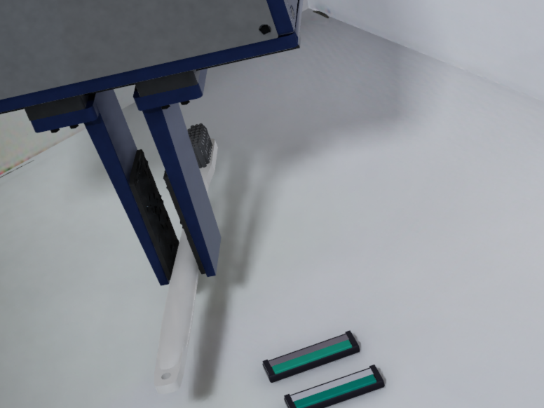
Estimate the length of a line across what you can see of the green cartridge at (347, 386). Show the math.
Real size ≈ 3.8 cm
Endpoints: (287, 407), (380, 375)
Size in pixels = sqrt((380 - 287)^2 + (407 - 375)^2) = 98 px
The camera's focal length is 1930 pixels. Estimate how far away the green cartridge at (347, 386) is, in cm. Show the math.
Distance from the camera = focal length * real size / size in pixels = 1930 * 3.8 / 98 = 74.8 cm
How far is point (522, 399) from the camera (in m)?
0.724
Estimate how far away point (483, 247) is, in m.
0.814
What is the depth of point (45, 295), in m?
0.866
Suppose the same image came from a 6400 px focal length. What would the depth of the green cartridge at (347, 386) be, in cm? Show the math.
Distance from the camera = focal length * real size / size in pixels = 6400 * 3.8 / 98 = 248.2 cm
